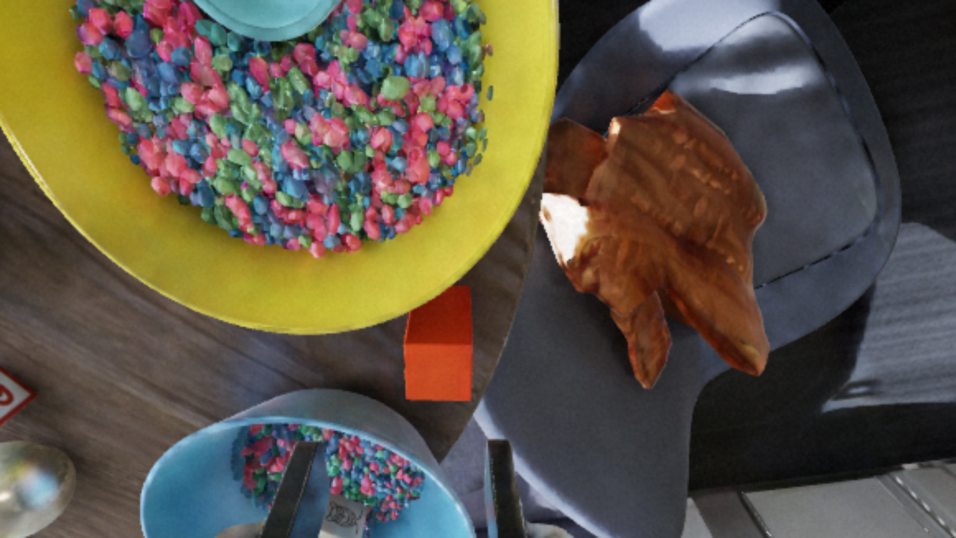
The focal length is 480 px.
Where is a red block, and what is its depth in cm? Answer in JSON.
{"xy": [445, 362], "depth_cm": 20.0}
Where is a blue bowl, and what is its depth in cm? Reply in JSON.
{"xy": [187, 481], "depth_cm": 26.2}
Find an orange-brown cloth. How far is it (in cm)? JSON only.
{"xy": [661, 221], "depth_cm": 73.0}
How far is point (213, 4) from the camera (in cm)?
14.6
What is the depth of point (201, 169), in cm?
18.6
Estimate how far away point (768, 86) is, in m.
0.77
